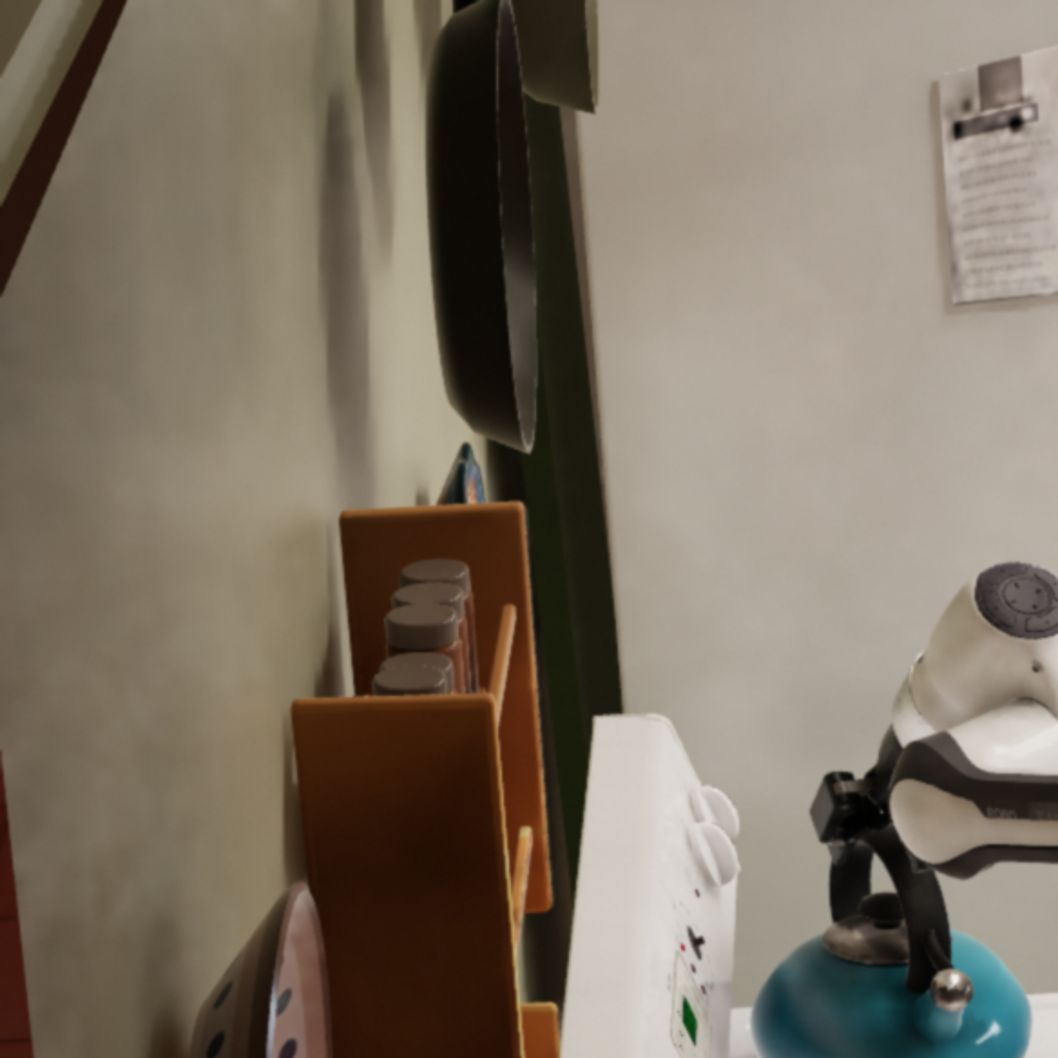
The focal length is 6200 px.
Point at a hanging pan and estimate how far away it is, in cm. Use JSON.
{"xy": [486, 75], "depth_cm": 361.7}
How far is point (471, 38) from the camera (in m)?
3.645
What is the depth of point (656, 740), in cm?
456.3
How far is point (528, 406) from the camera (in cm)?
381.0
